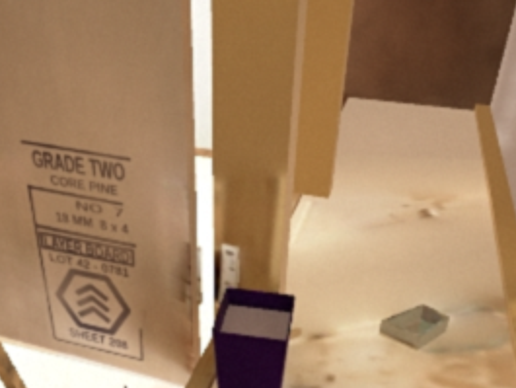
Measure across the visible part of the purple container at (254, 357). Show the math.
Actual span ≈ 7.4 cm
Opposite edges: (212, 342), (288, 352)
Span in the image = √((288 − 212)² + (352 − 342)²) = 77 px
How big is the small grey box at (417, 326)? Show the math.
Actual span ≈ 5.9 cm
Opposite edges: (391, 315), (437, 335)
Span in the image = √((437 − 391)² + (335 − 315)²) = 50 px
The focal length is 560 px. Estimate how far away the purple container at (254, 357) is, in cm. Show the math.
Depth = focal length × actual span ÷ span in the image = 560 × 7.4 ÷ 77 = 53.8 cm
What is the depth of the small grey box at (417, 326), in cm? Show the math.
Depth = focal length × actual span ÷ span in the image = 560 × 5.9 ÷ 50 = 66.1 cm
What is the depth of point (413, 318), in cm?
70.7
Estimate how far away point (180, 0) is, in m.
0.496
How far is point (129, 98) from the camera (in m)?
0.559
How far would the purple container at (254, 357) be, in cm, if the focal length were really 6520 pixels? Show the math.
Depth = focal length × actual span ÷ span in the image = 6520 × 7.4 ÷ 77 = 626.6 cm
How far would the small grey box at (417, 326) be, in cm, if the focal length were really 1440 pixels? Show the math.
Depth = focal length × actual span ÷ span in the image = 1440 × 5.9 ÷ 50 = 169.9 cm
